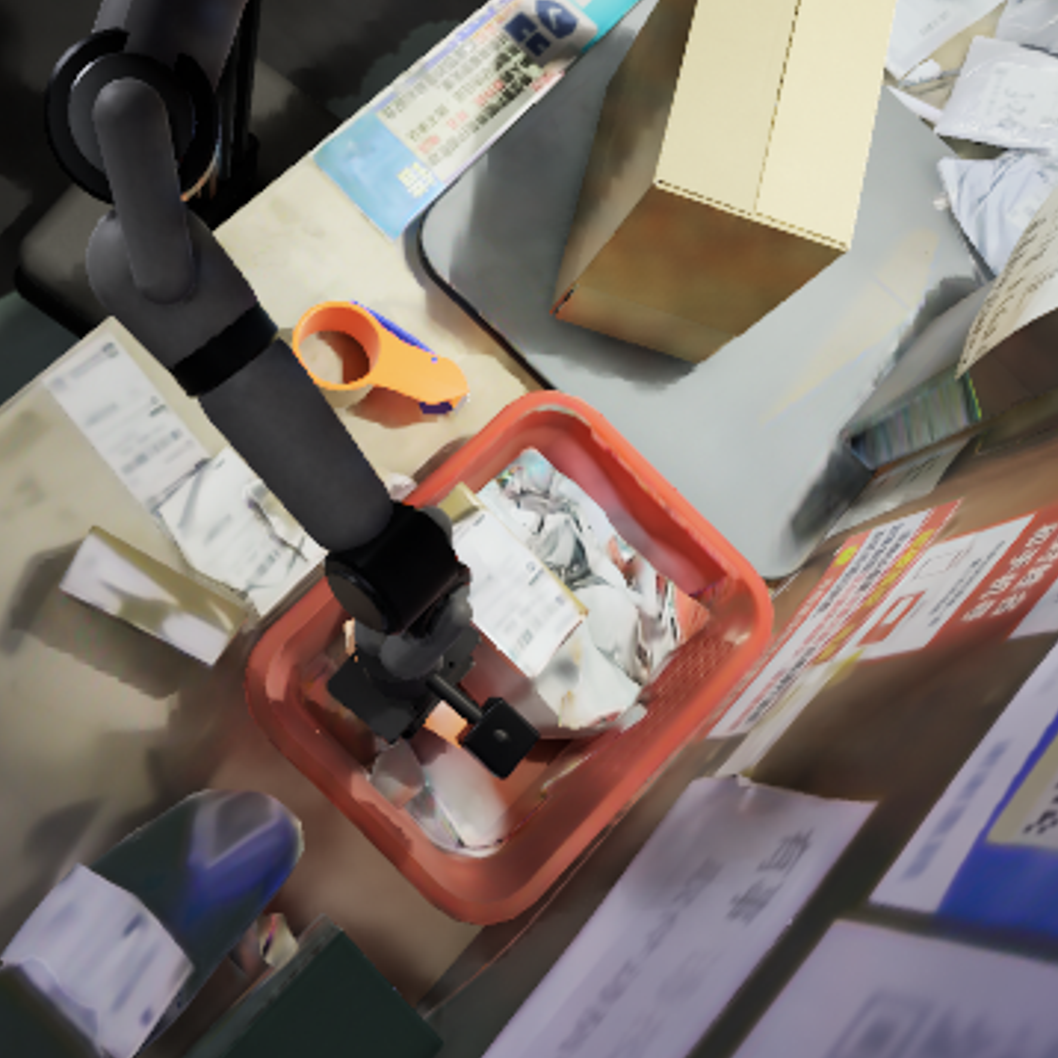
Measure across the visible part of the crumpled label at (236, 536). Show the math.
Actual size ≈ 12.7 cm
Edges: (186, 481), (286, 590)
Size in the image = √((286 − 186)² + (590 − 481)²) = 148 px
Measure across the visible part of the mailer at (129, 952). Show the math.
Actual size ≈ 13.0 cm
Edges: (73, 869), (174, 1019)
Size in the image = √((174 − 73)² + (1019 − 869)²) = 181 px
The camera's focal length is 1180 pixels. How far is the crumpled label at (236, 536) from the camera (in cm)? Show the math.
Depth = focal length × actual size ÷ size in the image = 1180 × 12.7 ÷ 148 = 101.3 cm
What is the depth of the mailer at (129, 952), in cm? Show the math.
Depth = focal length × actual size ÷ size in the image = 1180 × 13.0 ÷ 181 = 84.8 cm
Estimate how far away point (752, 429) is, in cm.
110.1
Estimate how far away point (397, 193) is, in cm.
111.4
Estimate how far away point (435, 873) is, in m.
0.91
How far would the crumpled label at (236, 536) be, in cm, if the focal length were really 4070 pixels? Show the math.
Depth = focal length × actual size ÷ size in the image = 4070 × 12.7 ÷ 148 = 349.2 cm
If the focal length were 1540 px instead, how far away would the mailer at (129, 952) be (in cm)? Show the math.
Depth = focal length × actual size ÷ size in the image = 1540 × 13.0 ÷ 181 = 110.6 cm
